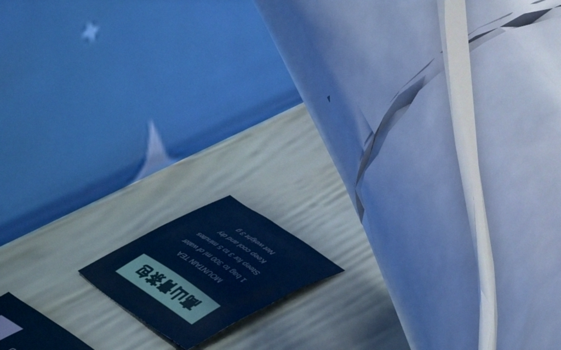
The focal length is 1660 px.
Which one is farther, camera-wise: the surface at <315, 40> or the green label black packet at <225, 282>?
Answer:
The green label black packet at <225, 282>.
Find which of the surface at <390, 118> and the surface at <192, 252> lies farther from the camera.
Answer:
The surface at <192, 252>.
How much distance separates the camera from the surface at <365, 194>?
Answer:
31.6 centimetres.
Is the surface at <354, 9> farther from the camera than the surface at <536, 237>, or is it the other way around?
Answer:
The surface at <354, 9>.
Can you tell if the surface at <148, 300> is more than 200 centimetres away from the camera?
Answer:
No.
